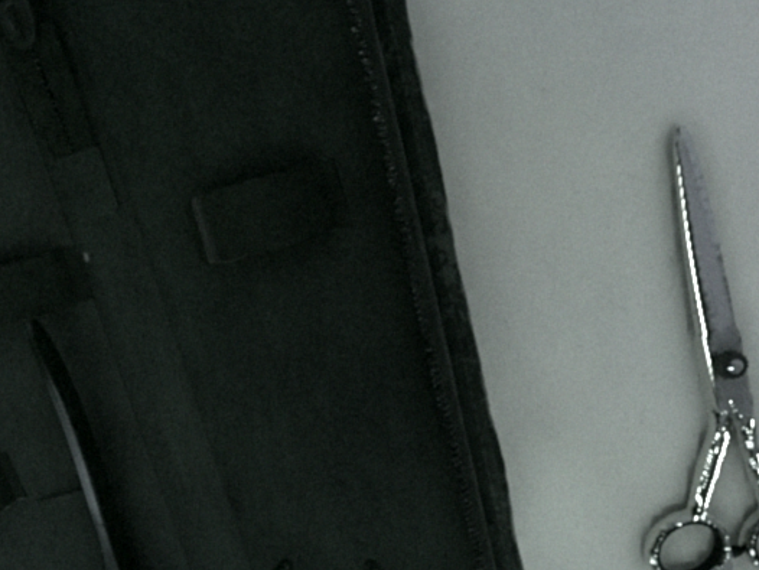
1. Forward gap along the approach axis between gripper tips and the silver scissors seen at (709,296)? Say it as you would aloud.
seventy-three millimetres
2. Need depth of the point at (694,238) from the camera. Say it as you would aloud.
one hundred seventy-three millimetres
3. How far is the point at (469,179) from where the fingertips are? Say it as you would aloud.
one hundred thirteen millimetres
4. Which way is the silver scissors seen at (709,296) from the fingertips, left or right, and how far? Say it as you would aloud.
right one hundred sixteen millimetres
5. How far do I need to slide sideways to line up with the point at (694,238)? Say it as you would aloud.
right one hundred nine millimetres
